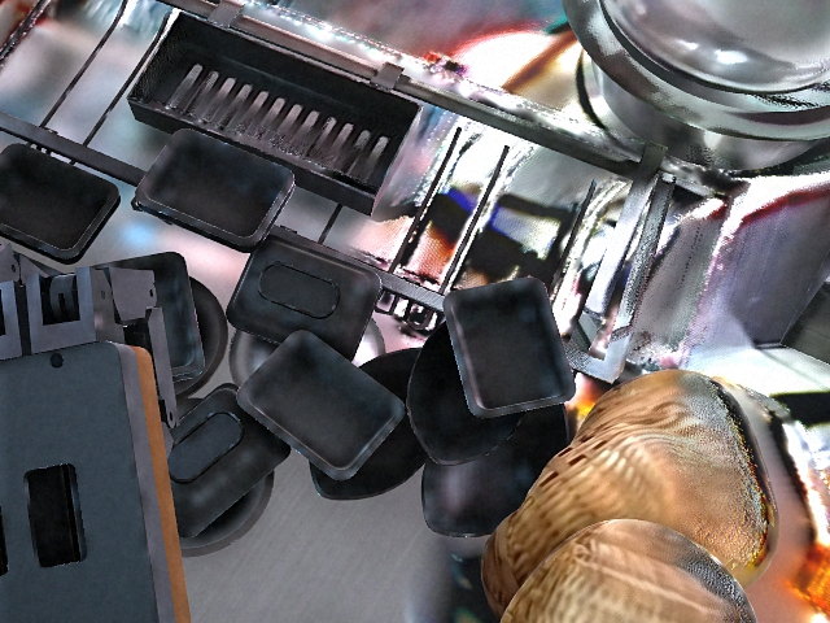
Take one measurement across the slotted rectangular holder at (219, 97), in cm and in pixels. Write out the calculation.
True span: about 20.9 cm
Edge pixels: (157, 47), (407, 150)
Apparent span = sqrt((407 - 157)^2 + (150 - 47)^2) = 270 px
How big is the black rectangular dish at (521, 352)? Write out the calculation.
True span: about 6.8 cm
Edge pixels: (456, 360), (559, 333)
Apparent span = sqrt((559 - 456)^2 + (360 - 333)^2) = 106 px
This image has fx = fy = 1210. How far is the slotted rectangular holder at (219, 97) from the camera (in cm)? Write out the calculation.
Depth = focal length * true span / apparent span = 1210 * 20.9 / 270 = 93.7 cm
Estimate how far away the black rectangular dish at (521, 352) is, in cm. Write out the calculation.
Depth = focal length * true span / apparent span = 1210 * 6.8 / 106 = 77.6 cm
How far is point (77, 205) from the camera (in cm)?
86.9
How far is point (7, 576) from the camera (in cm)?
43.5
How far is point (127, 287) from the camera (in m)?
0.476
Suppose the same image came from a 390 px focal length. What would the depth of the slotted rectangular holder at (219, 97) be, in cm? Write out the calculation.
Depth = focal length * true span / apparent span = 390 * 20.9 / 270 = 30.2 cm
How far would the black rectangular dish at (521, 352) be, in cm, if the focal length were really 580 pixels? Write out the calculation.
Depth = focal length * true span / apparent span = 580 * 6.8 / 106 = 37.2 cm
